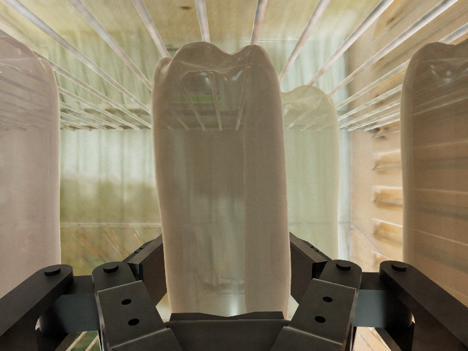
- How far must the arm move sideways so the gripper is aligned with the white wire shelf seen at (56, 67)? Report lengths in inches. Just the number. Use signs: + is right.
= -3.7
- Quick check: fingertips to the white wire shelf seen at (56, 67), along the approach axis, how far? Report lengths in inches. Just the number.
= 1.5
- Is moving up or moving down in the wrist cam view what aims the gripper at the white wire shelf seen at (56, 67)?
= up
